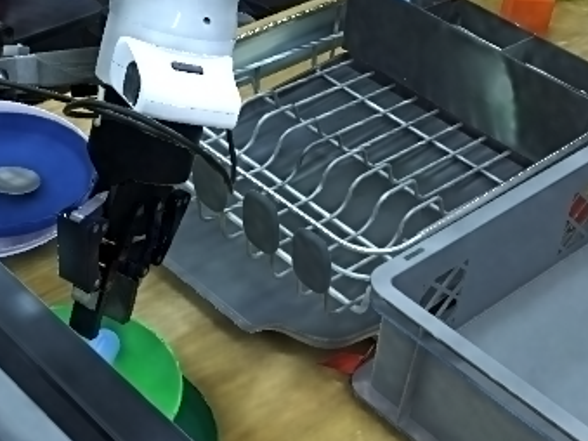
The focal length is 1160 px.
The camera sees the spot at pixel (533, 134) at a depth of 111.9 cm.
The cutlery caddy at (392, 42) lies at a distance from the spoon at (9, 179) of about 41.4 cm.
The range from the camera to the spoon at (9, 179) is 109.6 cm.
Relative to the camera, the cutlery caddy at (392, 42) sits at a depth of 120.3 cm.
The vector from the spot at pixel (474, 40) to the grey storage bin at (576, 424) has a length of 45.4 cm.
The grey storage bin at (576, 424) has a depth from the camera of 78.8 cm.
